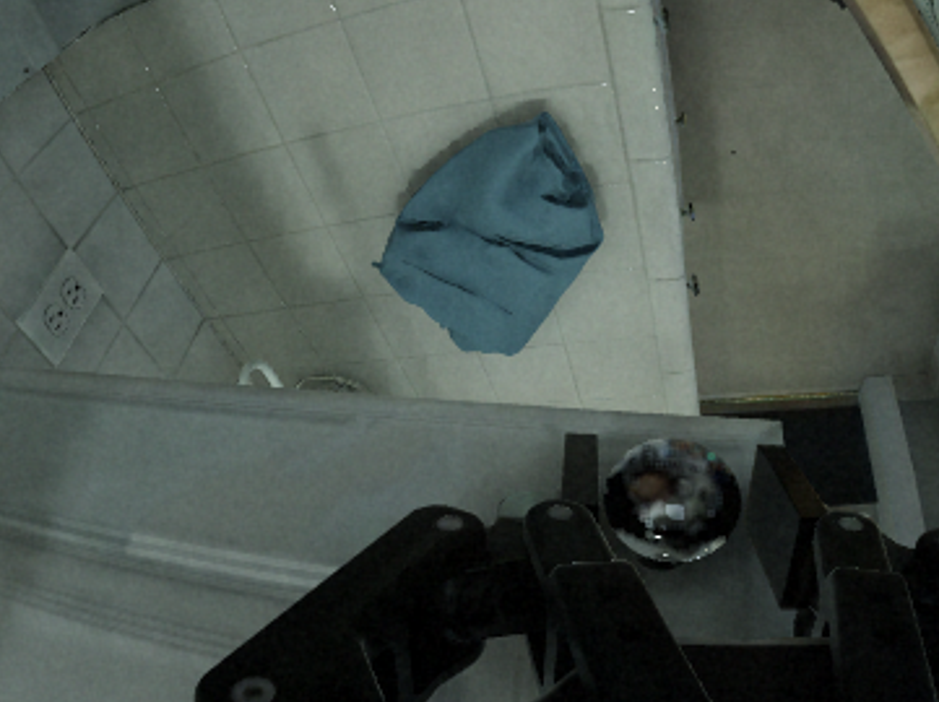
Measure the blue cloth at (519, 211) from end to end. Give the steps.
True span: about 21.2 cm
Opposite edges: (429, 316), (572, 151)
Span in the image = sqrt((572 - 429)^2 + (316 - 151)^2) = 218 px
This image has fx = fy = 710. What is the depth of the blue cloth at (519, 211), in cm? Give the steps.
Depth = focal length * true span / span in the image = 710 * 21.2 / 218 = 69.0 cm
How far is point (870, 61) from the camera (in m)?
1.397
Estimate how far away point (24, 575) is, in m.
0.162
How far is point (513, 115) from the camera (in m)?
0.623
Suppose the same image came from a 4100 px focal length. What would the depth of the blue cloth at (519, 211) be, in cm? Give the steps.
Depth = focal length * true span / span in the image = 4100 * 21.2 / 218 = 398.7 cm
